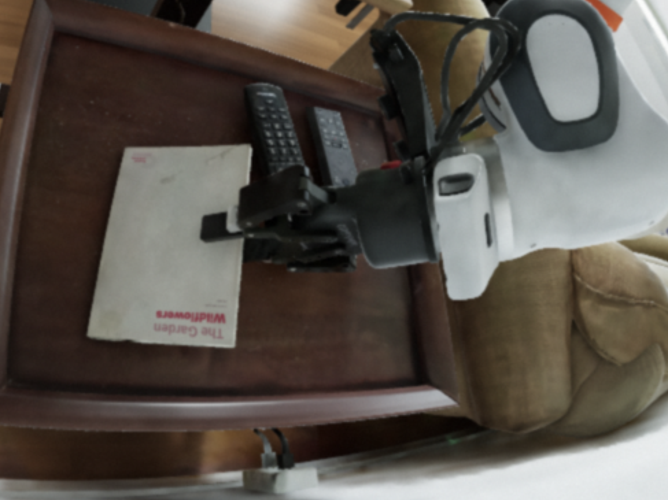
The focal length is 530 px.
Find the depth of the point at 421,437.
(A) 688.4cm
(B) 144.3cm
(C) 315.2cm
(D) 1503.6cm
(B)
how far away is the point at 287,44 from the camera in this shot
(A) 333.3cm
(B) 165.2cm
(B)
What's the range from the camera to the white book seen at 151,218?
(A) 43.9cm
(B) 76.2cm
(A)
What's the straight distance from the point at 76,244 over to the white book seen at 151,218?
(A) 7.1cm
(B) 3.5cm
(A)
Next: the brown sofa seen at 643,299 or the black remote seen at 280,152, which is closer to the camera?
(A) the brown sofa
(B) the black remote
(B)
